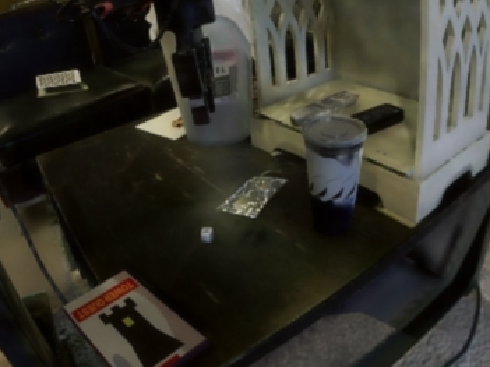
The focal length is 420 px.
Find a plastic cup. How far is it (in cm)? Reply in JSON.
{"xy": [331, 183], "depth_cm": 54.4}
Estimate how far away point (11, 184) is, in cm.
129.9
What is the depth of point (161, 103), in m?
1.534
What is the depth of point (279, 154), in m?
0.848
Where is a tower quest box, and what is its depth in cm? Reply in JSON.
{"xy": [140, 336], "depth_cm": 44.8}
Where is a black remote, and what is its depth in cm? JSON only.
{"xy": [373, 115], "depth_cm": 69.9}
